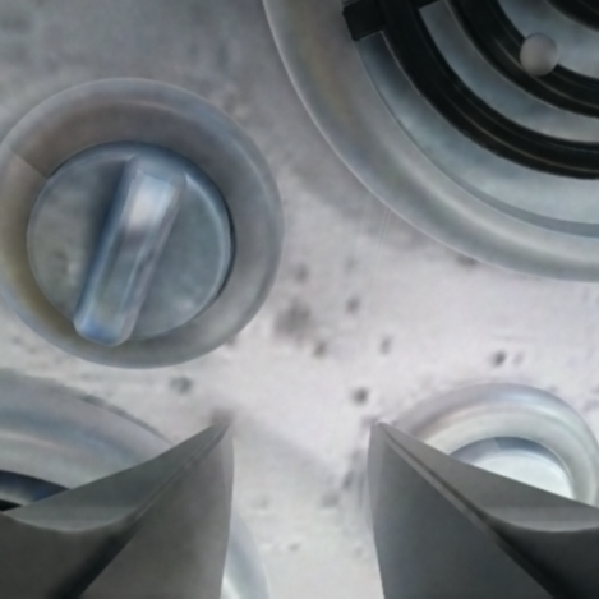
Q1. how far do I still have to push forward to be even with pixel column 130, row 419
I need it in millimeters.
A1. Still 16 millimeters.

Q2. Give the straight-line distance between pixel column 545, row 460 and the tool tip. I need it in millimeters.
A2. Close to 55 millimeters.

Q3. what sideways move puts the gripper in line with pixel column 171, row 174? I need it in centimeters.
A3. I'd say 2.1 centimeters to the left.

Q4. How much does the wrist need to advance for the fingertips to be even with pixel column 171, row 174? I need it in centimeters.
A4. 1.9 centimeters along the approach axis.

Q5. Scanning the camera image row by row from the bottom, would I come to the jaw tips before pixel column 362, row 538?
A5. No.

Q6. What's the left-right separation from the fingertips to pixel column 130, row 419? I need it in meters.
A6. 0.035 meters to the left, approximately.

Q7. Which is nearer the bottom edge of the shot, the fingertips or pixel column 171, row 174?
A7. The fingertips are nearer the bottom of the shot than pixel column 171, row 174.

